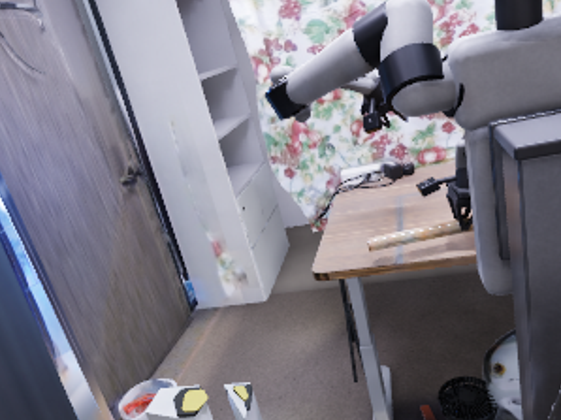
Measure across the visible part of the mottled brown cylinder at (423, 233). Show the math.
Physical size ≈ 20.8 cm
Opposite edges: (369, 245), (459, 226)
Size in pixels = √((459 - 369)² + (245 - 226)²) = 92 px
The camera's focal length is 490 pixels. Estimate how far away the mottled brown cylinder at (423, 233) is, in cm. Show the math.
Distance = focal length × physical size / size in pixels = 490 × 20.8 / 92 = 110.8 cm
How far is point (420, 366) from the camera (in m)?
2.116
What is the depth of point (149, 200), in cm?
270.0
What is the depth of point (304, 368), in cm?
230.3
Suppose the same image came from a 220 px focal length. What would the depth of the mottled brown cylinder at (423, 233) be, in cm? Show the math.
Distance = focal length × physical size / size in pixels = 220 × 20.8 / 92 = 49.7 cm
